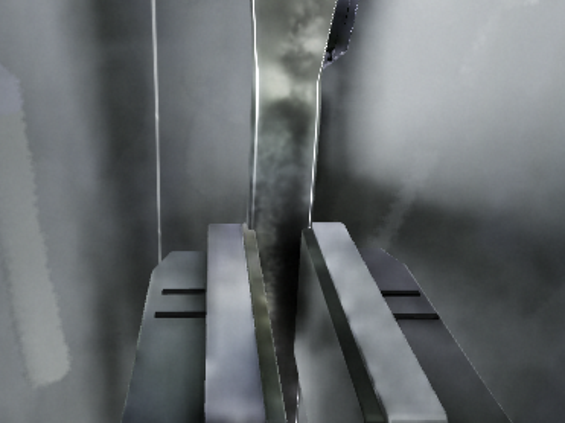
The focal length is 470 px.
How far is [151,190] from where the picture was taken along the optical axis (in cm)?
10.1

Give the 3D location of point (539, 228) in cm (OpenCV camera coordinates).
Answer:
(4.6, 0.2, 9.5)

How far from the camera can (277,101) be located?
0.060 meters

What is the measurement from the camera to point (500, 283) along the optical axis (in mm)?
105

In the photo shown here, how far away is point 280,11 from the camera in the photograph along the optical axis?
56mm

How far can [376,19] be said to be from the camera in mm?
93

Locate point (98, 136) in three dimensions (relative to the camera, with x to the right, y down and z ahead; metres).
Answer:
(-0.036, -0.015, 0.086)

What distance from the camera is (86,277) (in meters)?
0.096

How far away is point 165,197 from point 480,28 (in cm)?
7.1

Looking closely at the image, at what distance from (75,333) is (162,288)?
53 millimetres

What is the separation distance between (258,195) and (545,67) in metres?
0.056

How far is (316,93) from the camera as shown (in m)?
0.060

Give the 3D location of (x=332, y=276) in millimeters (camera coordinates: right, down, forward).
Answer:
(5, 7, 58)

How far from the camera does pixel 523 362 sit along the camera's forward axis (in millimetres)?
105

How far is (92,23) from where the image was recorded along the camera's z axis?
7.5 cm
